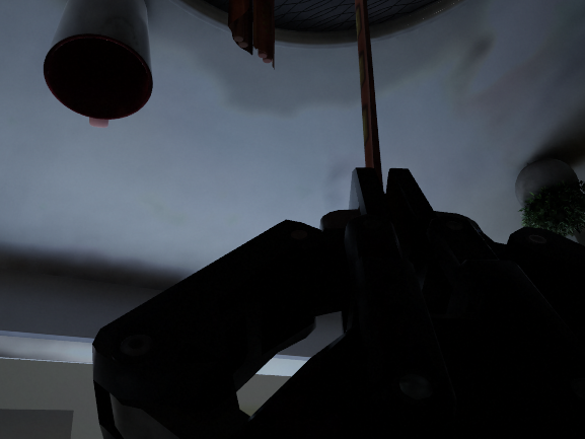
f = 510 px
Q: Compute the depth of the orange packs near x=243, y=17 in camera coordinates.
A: About 10.1in.
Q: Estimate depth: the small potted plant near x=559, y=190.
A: About 28.9in.
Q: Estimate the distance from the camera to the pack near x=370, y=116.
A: About 7.0in.
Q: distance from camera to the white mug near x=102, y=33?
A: About 15.8in.
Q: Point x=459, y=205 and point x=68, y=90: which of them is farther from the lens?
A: Point x=459, y=205.
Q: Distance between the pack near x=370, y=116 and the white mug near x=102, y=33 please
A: About 12.0in.
